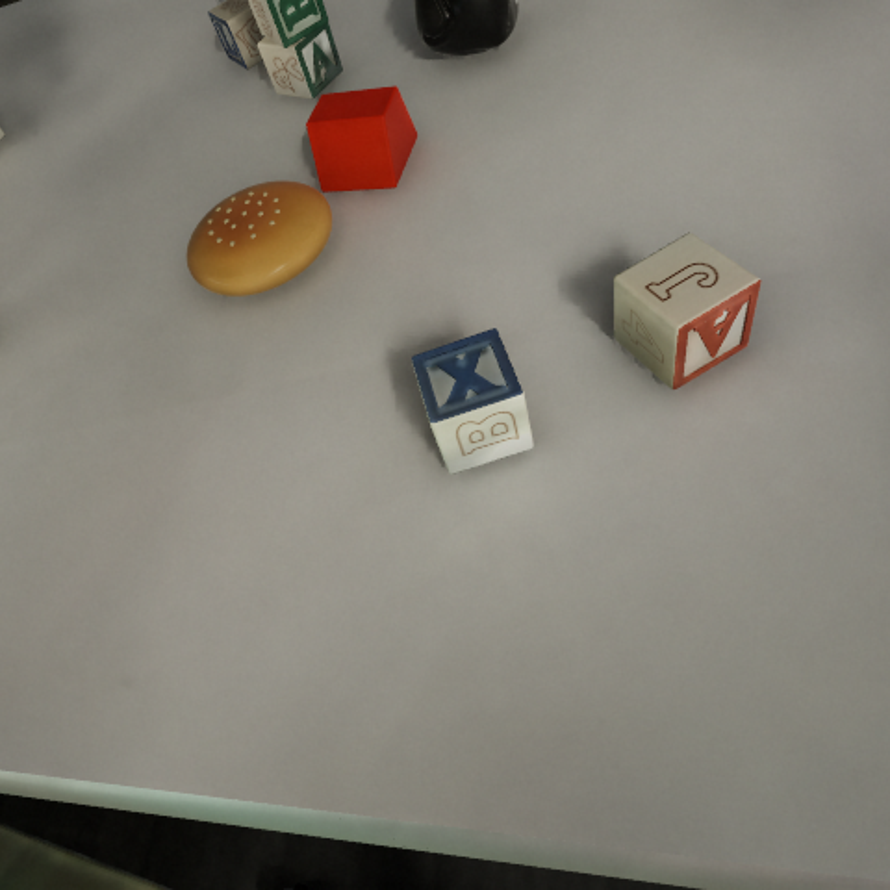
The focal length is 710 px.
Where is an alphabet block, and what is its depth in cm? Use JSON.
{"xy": [685, 317], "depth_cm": 21.0}
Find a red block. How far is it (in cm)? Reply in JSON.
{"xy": [347, 125], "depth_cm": 32.4}
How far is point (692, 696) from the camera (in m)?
0.181
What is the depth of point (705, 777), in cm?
17.0
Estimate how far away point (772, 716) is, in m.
0.174
